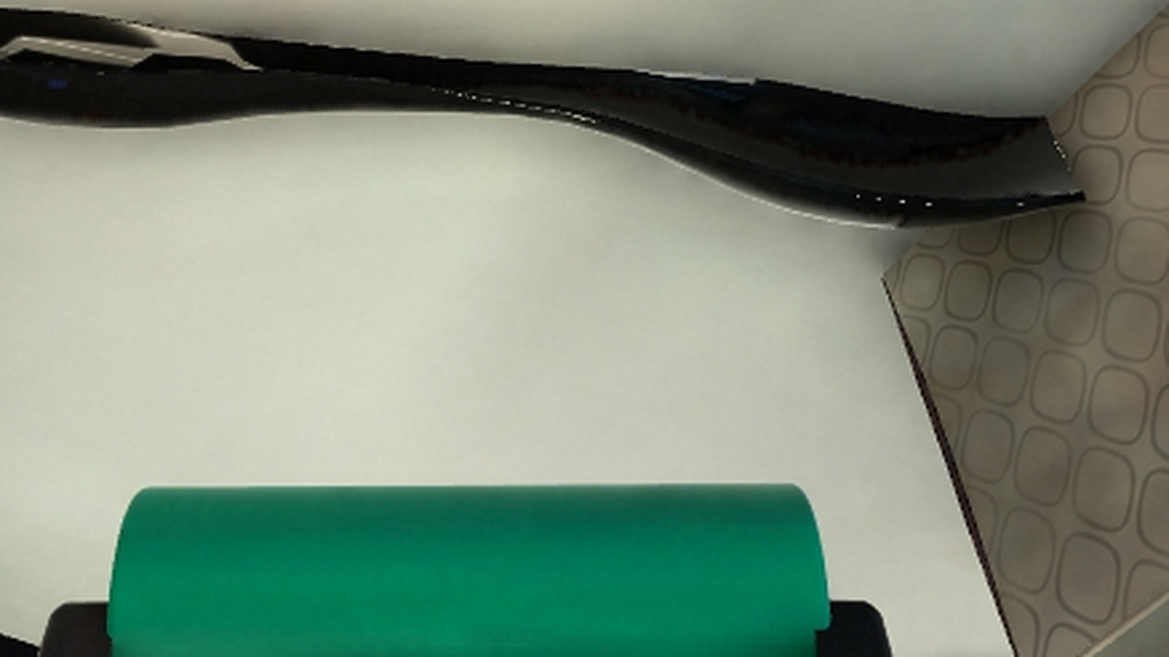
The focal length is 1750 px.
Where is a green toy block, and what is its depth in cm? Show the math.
Position in the image: (455, 615)
Opposite edges: (112, 652), (816, 646)
Apparent size = √((816 − 112)² + (652 − 646)²) = 704 px
True size ≈ 5.8 cm
Distance from the camera = focal length × true size ÷ apparent size = 1750 × 5.8 ÷ 704 = 14.4 cm
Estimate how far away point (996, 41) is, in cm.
35.1
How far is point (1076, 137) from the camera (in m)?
0.346
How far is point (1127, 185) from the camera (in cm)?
32.4
